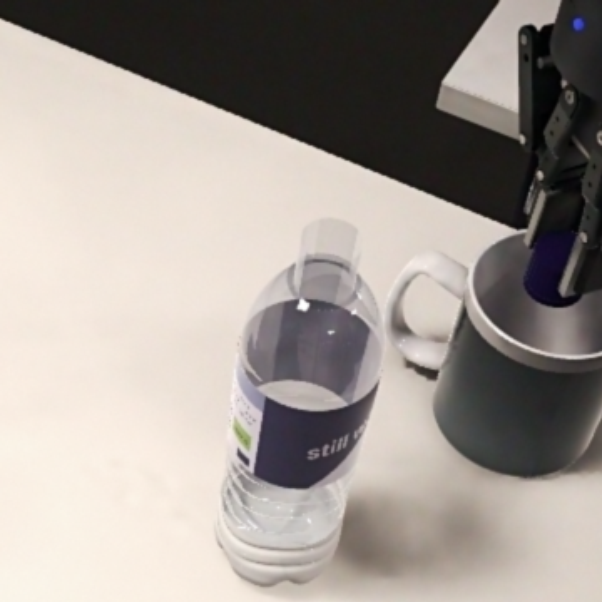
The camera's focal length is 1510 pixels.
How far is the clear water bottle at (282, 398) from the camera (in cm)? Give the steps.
Physical size ≈ 6.1 cm
Endpoints: (232, 387), (369, 418)
Size in the image = √((369 - 232)² + (418 - 387)²) = 140 px
Depth = focal length · physical size / size in the image = 1510 · 6.1 / 140 = 65.8 cm
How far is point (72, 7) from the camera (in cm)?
220.5
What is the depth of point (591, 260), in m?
0.697
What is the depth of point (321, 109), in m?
2.074
